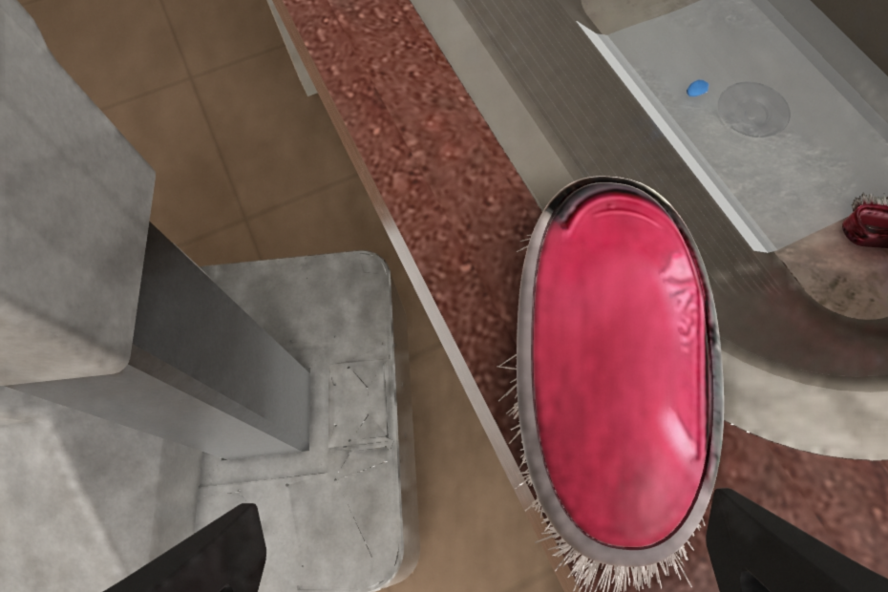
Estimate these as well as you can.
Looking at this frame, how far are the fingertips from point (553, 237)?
roughly 11.6 centimeters
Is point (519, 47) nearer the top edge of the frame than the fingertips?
yes
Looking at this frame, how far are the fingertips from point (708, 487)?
roughly 9.1 centimeters
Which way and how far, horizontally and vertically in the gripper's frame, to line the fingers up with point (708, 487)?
right: 6.8 centimeters / down: 3.4 centimeters
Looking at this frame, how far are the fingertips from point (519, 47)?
roughly 33.3 centimeters
